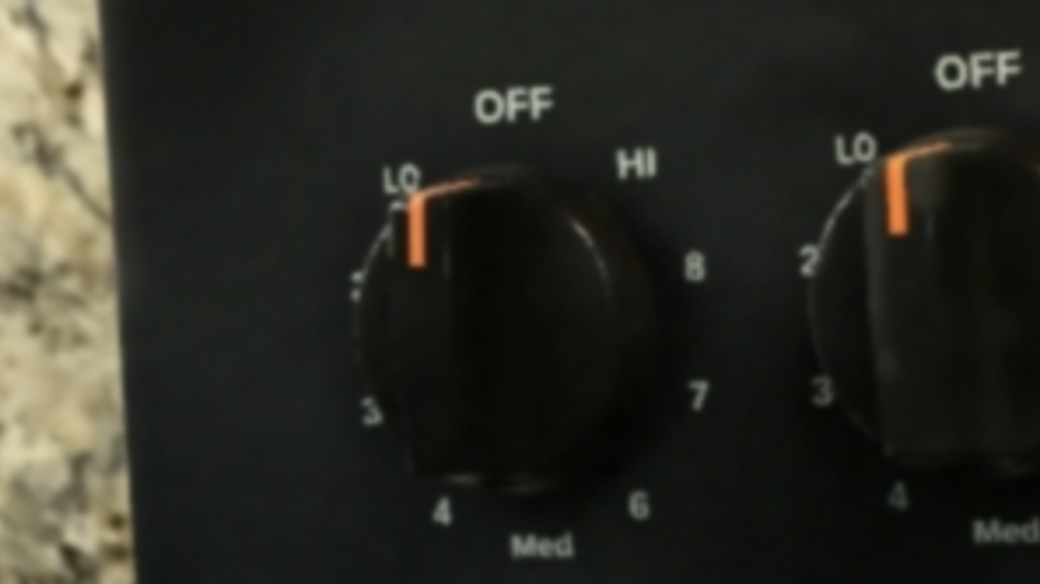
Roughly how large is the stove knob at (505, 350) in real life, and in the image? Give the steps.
Physical span ≈ 4.7 cm
Edges: (505, 164), (505, 492)
Apparent span = 492 − 164 = 328 px
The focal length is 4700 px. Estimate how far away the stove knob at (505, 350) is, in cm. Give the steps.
Depth = focal length × physical span / apparent span = 4700 × 4.7 / 328 = 67.3 cm
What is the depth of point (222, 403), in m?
0.70
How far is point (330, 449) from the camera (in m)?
0.70
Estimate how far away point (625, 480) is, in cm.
67.6
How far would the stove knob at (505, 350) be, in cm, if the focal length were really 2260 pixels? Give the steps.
Depth = focal length × physical span / apparent span = 2260 × 4.7 / 328 = 32.4 cm
